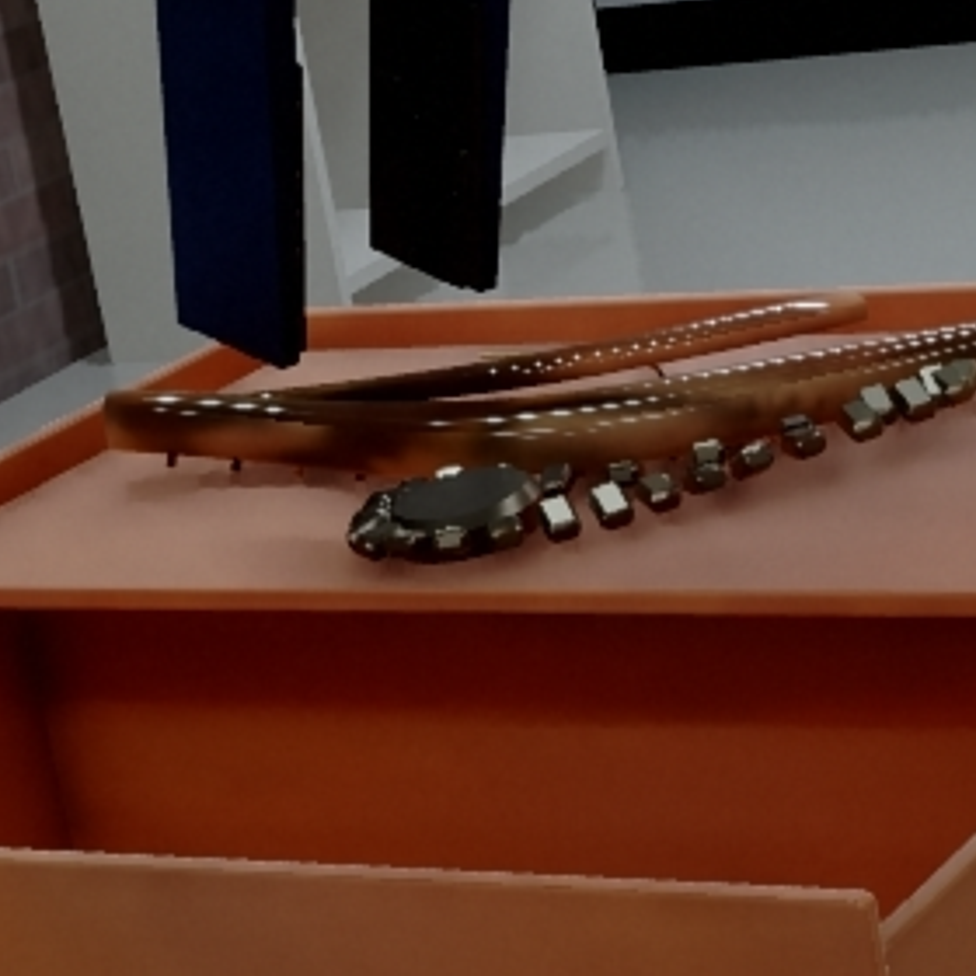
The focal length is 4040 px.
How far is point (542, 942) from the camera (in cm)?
50.5
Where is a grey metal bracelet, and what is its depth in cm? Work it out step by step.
Position in the image: (406, 517)
Opposite edges: (349, 532), (567, 495)
Size in pixels = sqrt((567 - 349)**2 + (532 - 495)**2) = 221 px
Real size ~ 3.7 cm
Depth = focal length * real size / size in pixels = 4040 * 3.7 / 221 = 67.6 cm
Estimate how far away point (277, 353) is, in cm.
65.6
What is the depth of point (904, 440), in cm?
65.3
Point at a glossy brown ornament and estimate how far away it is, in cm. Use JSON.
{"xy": [437, 430], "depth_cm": 66.4}
